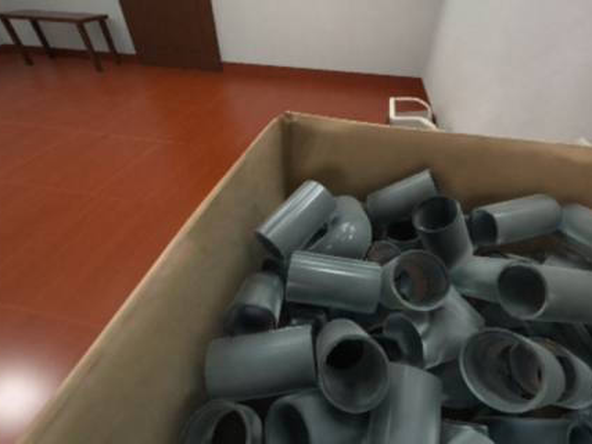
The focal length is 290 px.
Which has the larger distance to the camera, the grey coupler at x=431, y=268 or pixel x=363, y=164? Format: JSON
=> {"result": "pixel x=363, y=164"}
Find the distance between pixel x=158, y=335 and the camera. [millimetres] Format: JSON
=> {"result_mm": 105}
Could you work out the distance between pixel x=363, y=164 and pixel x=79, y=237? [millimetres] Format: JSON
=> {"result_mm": 1382}
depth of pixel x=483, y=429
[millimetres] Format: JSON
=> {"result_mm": 113}
